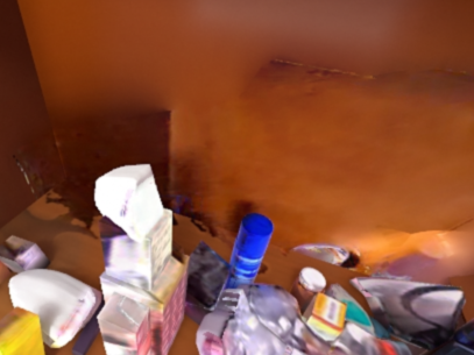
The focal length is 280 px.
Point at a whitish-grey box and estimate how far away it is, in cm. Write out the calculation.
Position in the image: (127, 319)
Endpoints: (103, 340), (151, 338)
Size in the image = √((151 - 103)² + (340 - 338)²) = 48 px
True size ≈ 5.9 cm
Distance = focal length · true size / size in the image = 280 · 5.9 / 48 = 34.4 cm
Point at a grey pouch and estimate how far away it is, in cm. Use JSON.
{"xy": [436, 324], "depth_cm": 42.9}
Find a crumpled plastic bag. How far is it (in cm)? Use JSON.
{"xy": [218, 342], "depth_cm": 37.2}
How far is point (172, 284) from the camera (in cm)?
33.8
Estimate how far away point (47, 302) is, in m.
0.424
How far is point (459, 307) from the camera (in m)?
0.411
